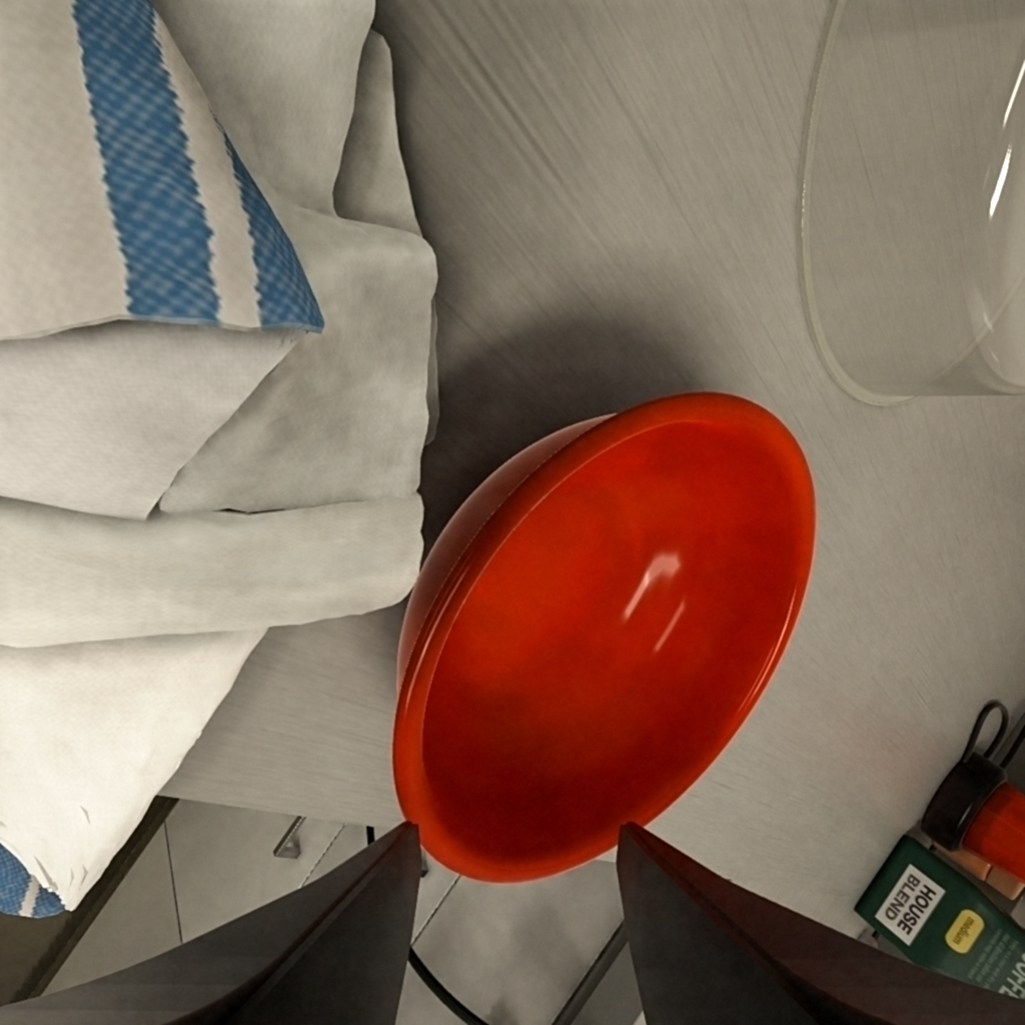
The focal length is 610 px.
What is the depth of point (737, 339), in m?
0.25
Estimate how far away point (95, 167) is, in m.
0.07
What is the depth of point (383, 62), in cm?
13.5
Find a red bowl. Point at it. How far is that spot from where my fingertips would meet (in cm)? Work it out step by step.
Where the fingertips would meet: pixel (519, 840), depth ≈ 11.2 cm
Red bowl: pixel (588, 542), depth ≈ 23.4 cm
Forward = object depth - fingertip depth = 23.4 - 11.2 = 12.2 cm
Right of the fingertips ≈ 2.8 cm
Down from the fingertips ≈ -4.9 cm
Distance = √(forward² + right² + down²) = √(12.2² + 2.8² + (-4.9)²) = 13.4 cm
